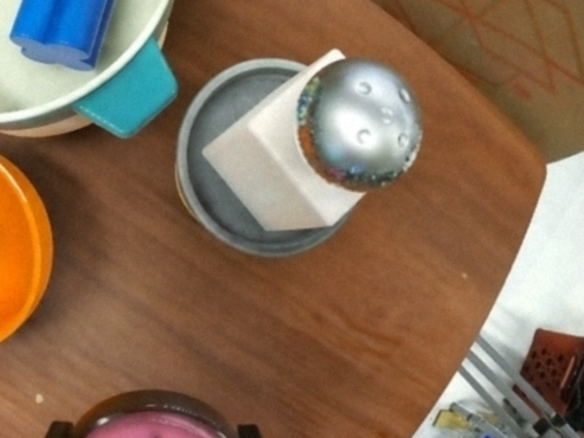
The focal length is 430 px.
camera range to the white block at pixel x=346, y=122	2.8 inches
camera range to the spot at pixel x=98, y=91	4.8 inches
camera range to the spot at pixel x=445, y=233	9.1 inches
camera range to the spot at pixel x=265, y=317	7.9 inches
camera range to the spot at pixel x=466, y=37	9.4 inches
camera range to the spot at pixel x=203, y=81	7.4 inches
